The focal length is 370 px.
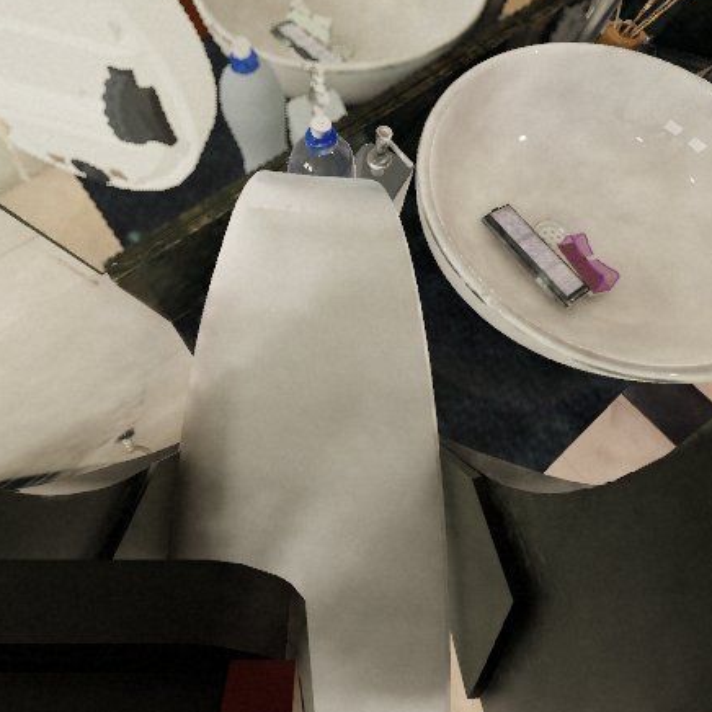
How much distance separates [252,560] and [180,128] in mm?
294

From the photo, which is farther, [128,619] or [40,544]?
[40,544]

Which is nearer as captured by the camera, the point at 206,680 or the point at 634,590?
the point at 206,680

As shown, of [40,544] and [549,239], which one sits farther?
[549,239]

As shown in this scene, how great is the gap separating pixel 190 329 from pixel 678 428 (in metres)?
1.545

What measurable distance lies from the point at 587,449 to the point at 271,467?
4.727ft

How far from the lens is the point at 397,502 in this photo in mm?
97

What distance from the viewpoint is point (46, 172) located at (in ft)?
0.690

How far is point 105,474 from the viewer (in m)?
0.078

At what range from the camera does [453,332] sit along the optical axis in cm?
47.9

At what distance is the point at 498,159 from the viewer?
48.3cm

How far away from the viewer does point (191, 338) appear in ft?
1.488

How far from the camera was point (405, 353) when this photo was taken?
0.344 ft

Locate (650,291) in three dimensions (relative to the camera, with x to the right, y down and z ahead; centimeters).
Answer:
(35.4, -9.3, 46.6)

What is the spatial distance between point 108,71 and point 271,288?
0.211 metres

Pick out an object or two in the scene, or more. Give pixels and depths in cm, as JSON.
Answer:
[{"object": "pleated filter", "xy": [551, 275], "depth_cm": 45.3}, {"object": "purple scrub brush", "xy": [598, 278], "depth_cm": 46.3}, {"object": "white sink bowl", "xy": [614, 151], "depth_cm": 48.9}]

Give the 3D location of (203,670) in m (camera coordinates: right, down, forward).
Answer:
(-0.007, 0.012, 0.018)

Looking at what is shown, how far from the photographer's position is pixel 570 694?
2.44 inches
